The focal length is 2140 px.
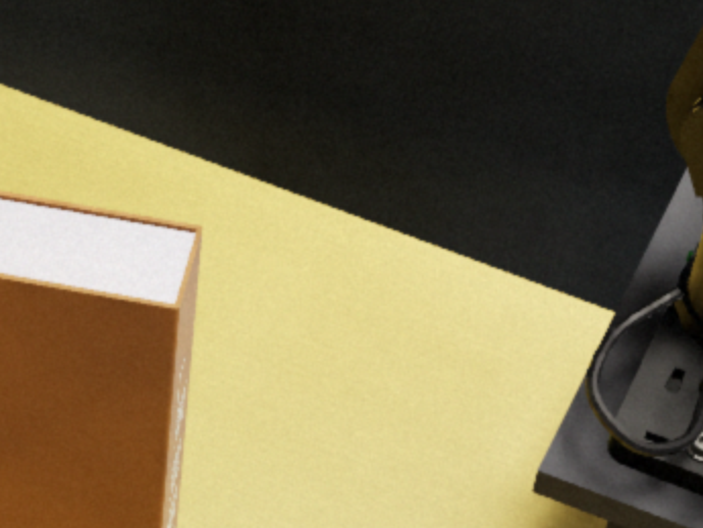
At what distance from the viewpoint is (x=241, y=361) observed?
104.7cm

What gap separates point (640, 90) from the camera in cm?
160.7

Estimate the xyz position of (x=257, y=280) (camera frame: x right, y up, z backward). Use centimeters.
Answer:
(-4.8, -0.8, -109.3)

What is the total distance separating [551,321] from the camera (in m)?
1.10

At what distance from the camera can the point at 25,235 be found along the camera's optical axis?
69.9 centimetres

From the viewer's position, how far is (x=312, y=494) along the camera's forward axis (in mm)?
987

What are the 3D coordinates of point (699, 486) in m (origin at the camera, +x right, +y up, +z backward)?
(0.131, -0.084, -0.809)

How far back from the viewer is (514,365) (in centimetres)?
106.8

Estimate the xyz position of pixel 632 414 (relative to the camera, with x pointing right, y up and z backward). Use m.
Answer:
(0.108, -0.058, -0.826)

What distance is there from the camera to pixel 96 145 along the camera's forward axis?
1160 mm

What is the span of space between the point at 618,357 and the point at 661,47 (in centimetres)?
74.5

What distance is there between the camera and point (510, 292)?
1.11 m

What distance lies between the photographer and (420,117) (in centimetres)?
168.9
